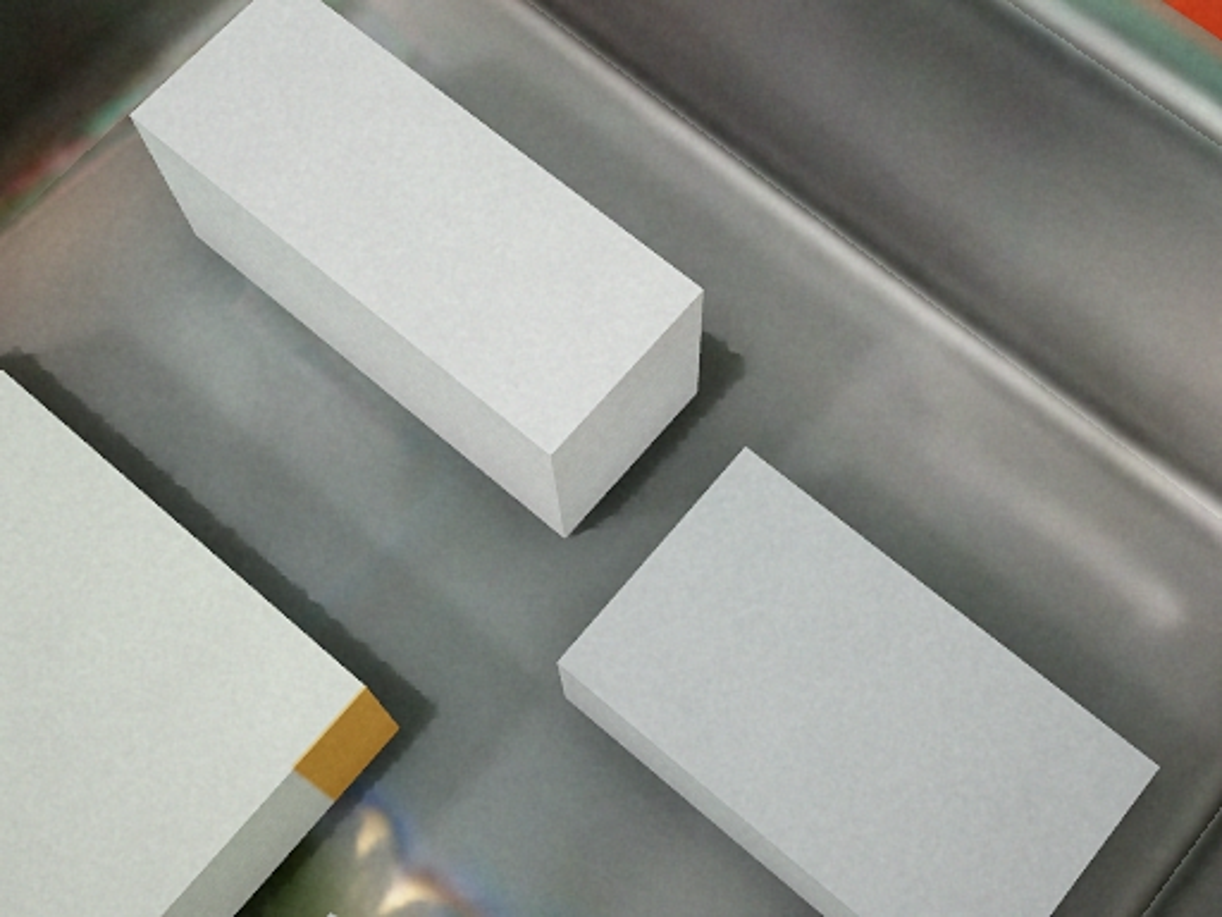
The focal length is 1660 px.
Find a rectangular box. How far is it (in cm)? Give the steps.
Location: (304, 132)
Edge pixels: (195, 53), (658, 434)
Apparent span = sqrt((658 - 195)**2 + (434 - 53)**2) = 600 px
Physical span ~ 10.0 cm
Depth = focal length * physical span / apparent span = 1660 * 10.0 / 600 = 27.7 cm
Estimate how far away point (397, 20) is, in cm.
32.7
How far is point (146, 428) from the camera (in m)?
0.299
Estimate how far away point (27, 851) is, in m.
0.241
